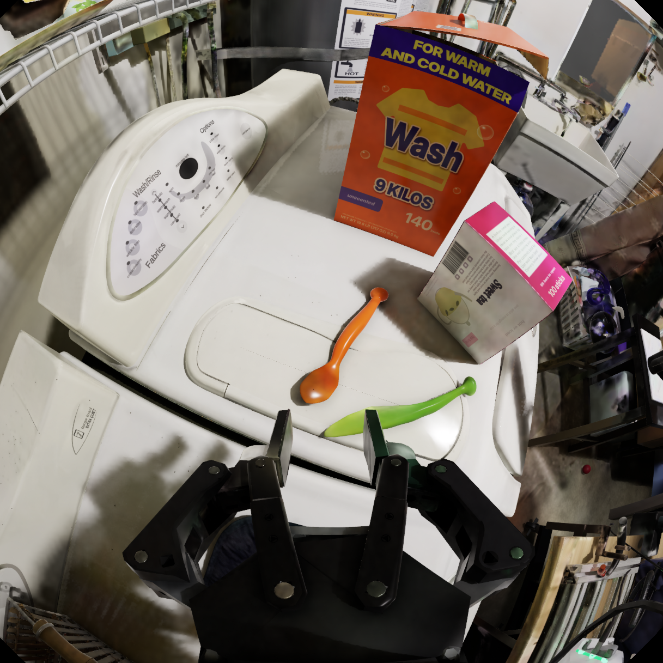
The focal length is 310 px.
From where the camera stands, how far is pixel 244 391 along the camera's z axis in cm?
30.8

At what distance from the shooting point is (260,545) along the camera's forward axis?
7.7 cm

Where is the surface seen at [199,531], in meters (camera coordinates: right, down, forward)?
(-0.050, 0.076, 0.093)

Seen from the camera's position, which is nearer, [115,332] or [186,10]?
[115,332]

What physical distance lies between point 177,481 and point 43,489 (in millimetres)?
161

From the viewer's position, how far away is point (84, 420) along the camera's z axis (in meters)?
0.25

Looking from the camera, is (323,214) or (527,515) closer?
(323,214)

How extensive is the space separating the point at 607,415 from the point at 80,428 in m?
1.96

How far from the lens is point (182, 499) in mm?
93

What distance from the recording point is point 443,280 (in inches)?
12.92

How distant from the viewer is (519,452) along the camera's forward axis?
1.250 feet

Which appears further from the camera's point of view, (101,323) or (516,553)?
(101,323)

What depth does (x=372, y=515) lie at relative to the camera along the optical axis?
0.294 ft

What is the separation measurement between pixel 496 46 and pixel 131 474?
6.476 feet

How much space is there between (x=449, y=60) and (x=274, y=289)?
1.036 feet

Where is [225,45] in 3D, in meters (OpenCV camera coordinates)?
(-0.328, -0.895, 0.635)

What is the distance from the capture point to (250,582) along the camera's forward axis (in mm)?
70
